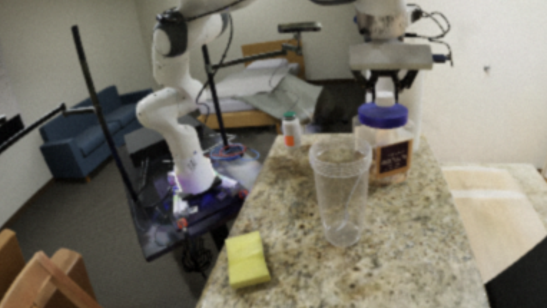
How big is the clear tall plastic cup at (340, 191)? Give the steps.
Real span ≈ 20.1 cm
Edge pixels: (340, 134), (340, 246)
Span in the image = 246 - 134 = 112 px
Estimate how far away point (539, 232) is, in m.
0.551
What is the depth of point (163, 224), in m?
0.999
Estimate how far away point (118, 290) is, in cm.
160.6
